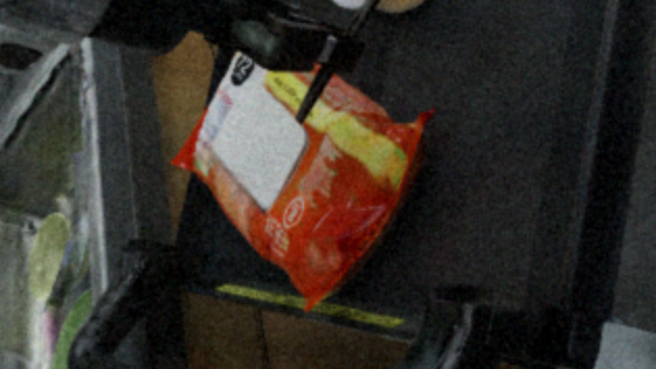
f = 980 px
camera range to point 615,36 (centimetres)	54.9
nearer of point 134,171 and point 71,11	point 71,11
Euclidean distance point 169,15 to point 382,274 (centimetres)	24.7
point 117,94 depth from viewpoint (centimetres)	99.9
